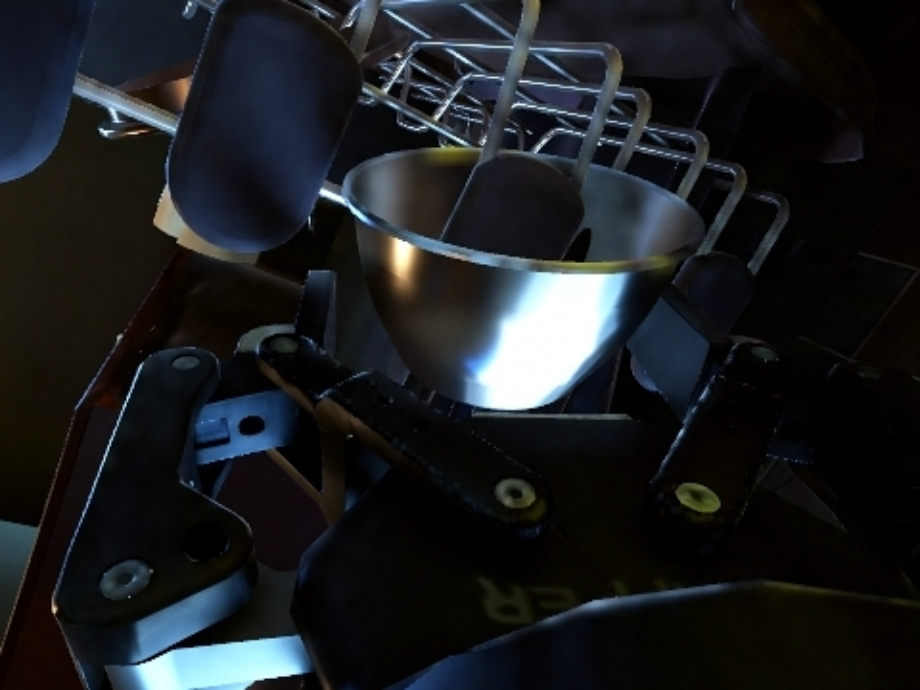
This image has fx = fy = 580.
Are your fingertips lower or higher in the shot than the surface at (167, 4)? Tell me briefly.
The fingertips are lower in the shot.
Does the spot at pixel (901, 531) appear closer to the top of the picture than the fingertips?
No.
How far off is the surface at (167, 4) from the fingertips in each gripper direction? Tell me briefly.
I'd say 17cm to the left, 7cm up and 30cm forward.
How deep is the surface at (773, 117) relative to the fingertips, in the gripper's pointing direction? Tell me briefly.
Something like 10cm.
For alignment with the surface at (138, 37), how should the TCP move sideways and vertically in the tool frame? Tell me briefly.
About 19cm to the left and 5cm up.
